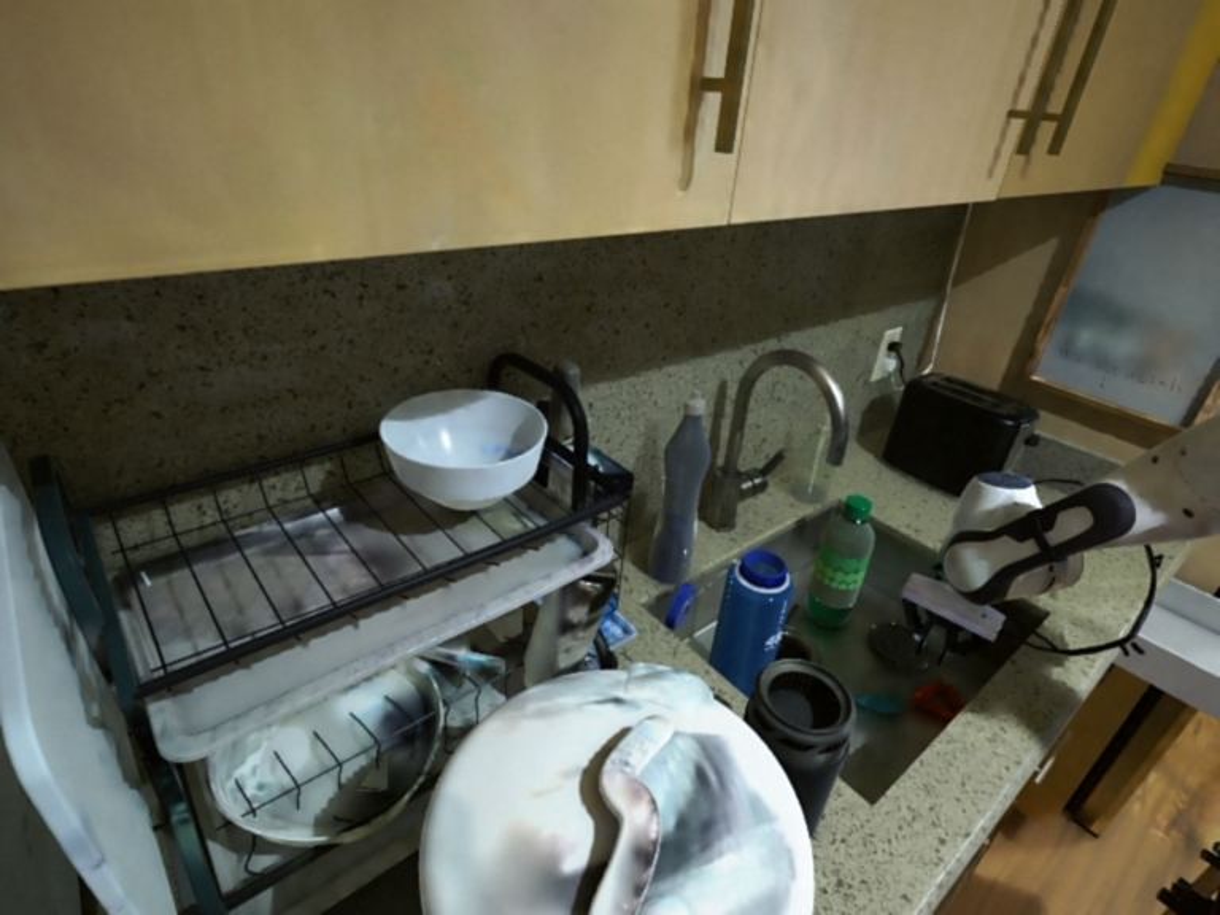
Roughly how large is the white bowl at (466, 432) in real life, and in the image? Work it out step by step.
Real size ≈ 14.0 cm
Edge pixels: (386, 449), (541, 449)
Size in pixels = 541 - 386 = 155 px
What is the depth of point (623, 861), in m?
0.38
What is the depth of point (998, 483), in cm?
90.0
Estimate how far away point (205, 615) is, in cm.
53.6
